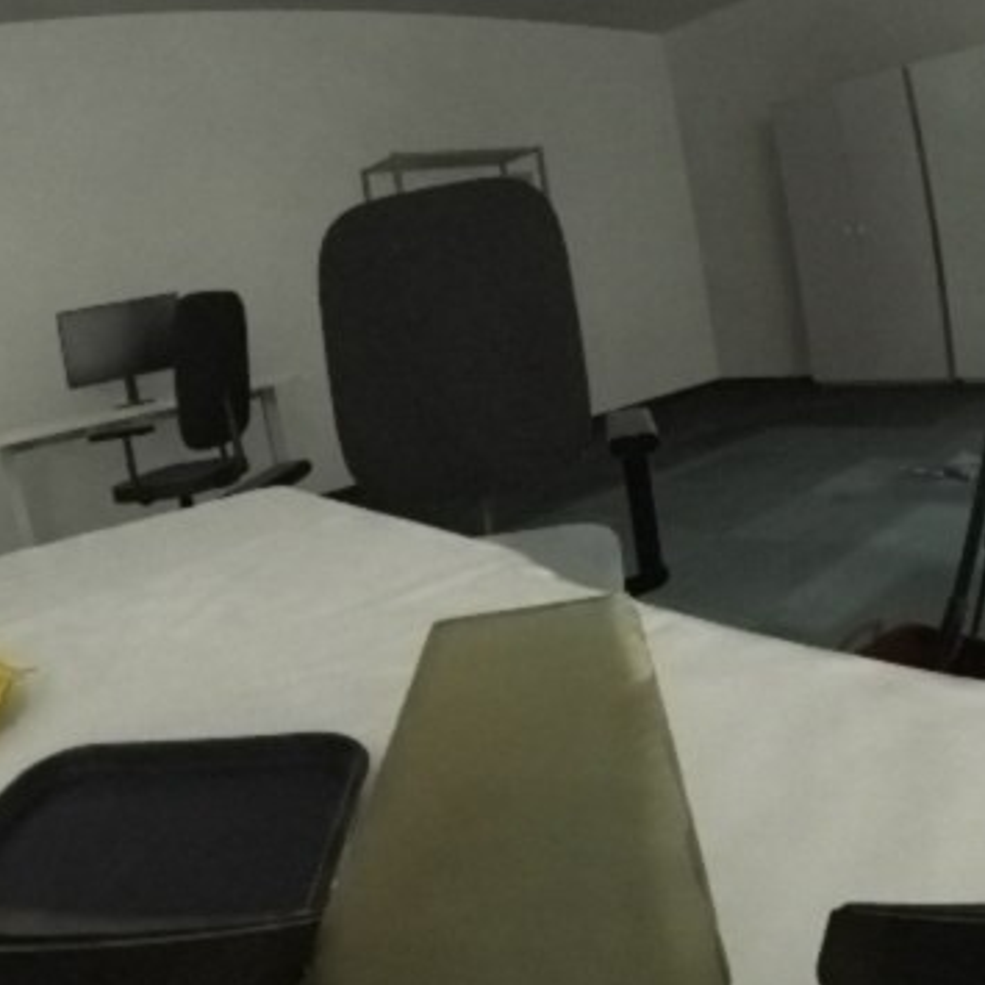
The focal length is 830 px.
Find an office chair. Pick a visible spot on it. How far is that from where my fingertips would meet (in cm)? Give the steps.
Where the fingertips would meet: at (589, 953), depth ≈ 7.6 cm
Office chair: at (461, 384), depth ≈ 143.8 cm
Forward = object depth − fingertip depth = 143.8 − 7.6 = 136.2 cm
Right of the fingertips ≈ -18.3 cm
Down from the fingertips ≈ -4.6 cm
Distance = √(forward² + right² + down²) = √(136.2² + (-18.3)² + (-4.6)²) = 137.5 cm
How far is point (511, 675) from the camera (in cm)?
11.7
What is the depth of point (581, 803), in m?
0.08
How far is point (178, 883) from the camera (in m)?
0.21
